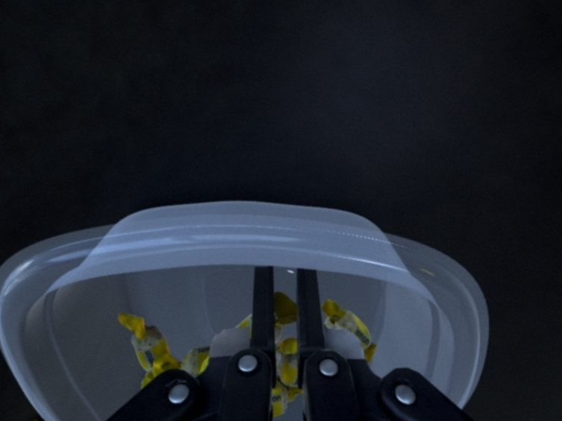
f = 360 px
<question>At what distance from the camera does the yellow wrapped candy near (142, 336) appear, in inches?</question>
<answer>7.0</answer>
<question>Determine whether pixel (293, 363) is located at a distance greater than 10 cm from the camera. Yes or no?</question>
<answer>Yes.</answer>
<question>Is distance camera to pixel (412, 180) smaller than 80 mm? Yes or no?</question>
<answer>No.</answer>
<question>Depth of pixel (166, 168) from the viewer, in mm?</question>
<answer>146</answer>
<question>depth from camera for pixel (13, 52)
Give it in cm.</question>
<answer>12.2</answer>
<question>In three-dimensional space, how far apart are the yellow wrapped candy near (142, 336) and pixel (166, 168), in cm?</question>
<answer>9.0</answer>
